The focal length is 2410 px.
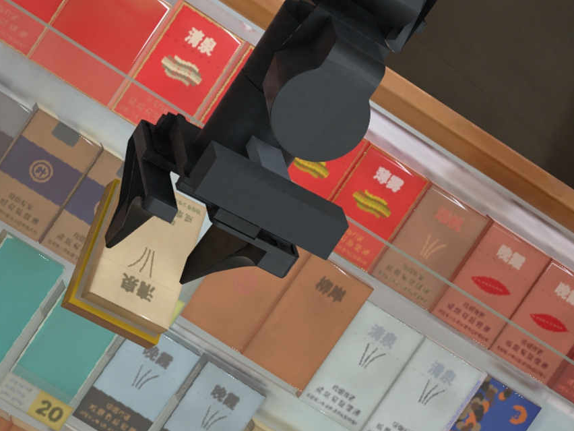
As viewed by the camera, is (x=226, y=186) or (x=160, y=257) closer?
(x=226, y=186)

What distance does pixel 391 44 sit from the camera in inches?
56.12

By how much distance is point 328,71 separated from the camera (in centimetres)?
134.8

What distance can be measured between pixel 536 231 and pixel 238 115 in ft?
1.40

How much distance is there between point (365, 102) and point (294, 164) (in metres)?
0.37

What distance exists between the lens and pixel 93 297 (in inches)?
59.52

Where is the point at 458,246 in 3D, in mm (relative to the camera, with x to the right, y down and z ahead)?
(125, 23, 1763)

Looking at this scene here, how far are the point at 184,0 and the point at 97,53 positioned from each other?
2.87 inches

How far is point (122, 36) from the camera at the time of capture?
168.2 cm

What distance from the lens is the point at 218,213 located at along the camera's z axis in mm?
1425

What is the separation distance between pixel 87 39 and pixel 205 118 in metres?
0.10

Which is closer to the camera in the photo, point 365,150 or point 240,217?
point 240,217

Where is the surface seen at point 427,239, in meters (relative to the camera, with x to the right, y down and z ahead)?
(0.102, 0.018, 1.757)

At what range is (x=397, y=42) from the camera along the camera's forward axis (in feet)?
4.68

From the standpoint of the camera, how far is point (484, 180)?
5.827 feet

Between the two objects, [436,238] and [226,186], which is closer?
[226,186]

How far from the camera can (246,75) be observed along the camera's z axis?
143.4 cm
